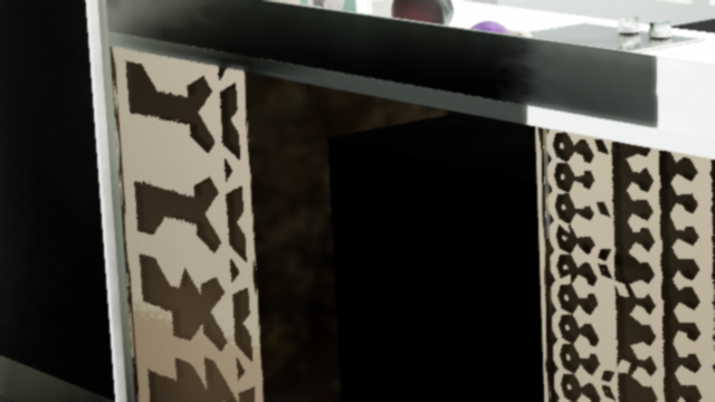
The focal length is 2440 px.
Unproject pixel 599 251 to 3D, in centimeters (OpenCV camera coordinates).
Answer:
(35.2, 7.4, 355.2)

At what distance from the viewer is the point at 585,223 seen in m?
3.566

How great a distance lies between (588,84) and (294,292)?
1.012 meters

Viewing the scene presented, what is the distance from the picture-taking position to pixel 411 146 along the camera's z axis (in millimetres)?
4107

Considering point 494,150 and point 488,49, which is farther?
point 494,150

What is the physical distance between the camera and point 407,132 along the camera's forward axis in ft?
13.887

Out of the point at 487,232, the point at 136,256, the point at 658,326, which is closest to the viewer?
the point at 658,326

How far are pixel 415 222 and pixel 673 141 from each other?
0.761 meters

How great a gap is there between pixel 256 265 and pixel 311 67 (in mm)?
436

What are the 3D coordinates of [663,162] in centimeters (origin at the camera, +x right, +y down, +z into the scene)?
(42.9, -5.4, 342.3)

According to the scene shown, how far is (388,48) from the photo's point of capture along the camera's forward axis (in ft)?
12.732

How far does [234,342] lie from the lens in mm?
4402

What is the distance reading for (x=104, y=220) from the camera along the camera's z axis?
184.88 inches

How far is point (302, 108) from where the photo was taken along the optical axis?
169.60 inches

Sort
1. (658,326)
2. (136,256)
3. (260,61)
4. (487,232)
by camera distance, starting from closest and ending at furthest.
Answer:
(658,326), (487,232), (260,61), (136,256)

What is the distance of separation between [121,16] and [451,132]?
2.343 feet

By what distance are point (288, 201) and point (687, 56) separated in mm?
779

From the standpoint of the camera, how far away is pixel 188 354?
4538 mm

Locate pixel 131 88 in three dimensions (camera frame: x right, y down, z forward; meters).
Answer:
(-0.422, -0.210, 4.556)

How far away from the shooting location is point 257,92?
4.245 meters

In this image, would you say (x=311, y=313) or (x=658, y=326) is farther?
(x=311, y=313)

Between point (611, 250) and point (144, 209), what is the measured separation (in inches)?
51.64
